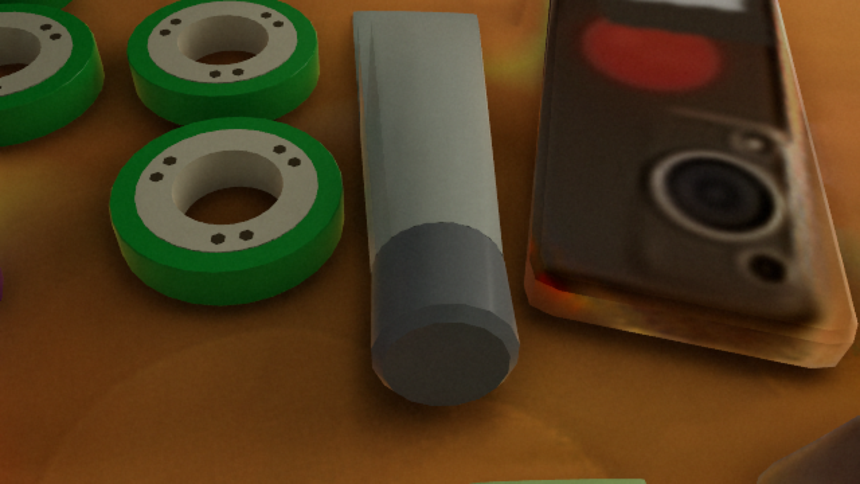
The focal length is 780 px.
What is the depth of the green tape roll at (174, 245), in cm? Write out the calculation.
Real size ~ 5.1 cm
Edges: (111, 224), (343, 198)
Size in pixels = sqrt((343 - 111)**2 + (224 - 198)**2) = 233 px
Depth = focal length * real size / size in pixels = 780 * 5.1 / 233 = 17.1 cm
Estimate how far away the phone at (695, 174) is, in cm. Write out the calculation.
Real size ~ 7.0 cm
Edges: (535, 160), (823, 186)
Size in pixels = sqrt((823 - 535)**2 + (186 - 160)**2) = 289 px
Depth = focal length * real size / size in pixels = 780 * 7.0 / 289 = 18.9 cm
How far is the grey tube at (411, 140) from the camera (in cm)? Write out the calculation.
Real size ~ 3.2 cm
Edges: (361, 144), (490, 134)
Size in pixels = sqrt((490 - 361)**2 + (144 - 134)**2) = 129 px
Depth = focal length * real size / size in pixels = 780 * 3.2 / 129 = 19.3 cm
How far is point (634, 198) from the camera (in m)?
0.185
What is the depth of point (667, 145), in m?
0.199
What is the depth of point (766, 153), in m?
0.198
